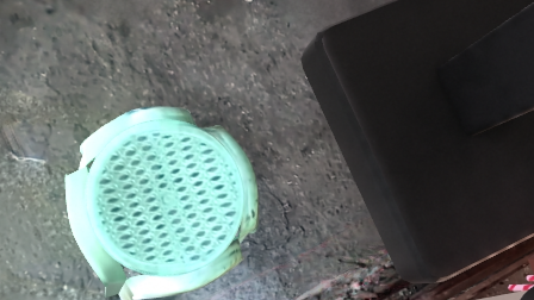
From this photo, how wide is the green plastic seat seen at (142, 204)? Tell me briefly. Somewhere near 327 millimetres.
